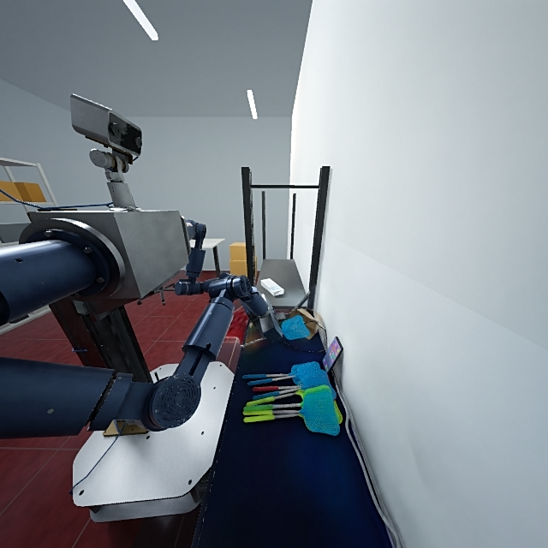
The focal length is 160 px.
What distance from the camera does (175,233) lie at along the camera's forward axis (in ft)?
1.892

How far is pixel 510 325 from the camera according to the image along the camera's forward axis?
0.179 m

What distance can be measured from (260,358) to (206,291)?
1.457 ft

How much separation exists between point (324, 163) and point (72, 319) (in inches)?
47.31

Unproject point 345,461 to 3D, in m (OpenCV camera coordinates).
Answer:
(0.190, 0.496, 0.437)

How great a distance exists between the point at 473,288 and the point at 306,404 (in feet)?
1.772

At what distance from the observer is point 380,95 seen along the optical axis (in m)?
0.407

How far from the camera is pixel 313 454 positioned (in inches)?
17.66

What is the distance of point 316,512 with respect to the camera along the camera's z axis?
36.3cm

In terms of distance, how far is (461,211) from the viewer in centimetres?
22.8

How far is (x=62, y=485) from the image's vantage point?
2.753ft

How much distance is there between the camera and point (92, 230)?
318 mm

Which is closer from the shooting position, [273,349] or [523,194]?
[523,194]

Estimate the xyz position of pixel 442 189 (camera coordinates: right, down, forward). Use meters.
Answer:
(0.259, -0.130, 0.254)

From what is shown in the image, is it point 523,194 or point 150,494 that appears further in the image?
point 150,494

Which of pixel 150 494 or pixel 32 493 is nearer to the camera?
pixel 150 494

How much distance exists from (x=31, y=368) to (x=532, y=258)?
59.6 centimetres
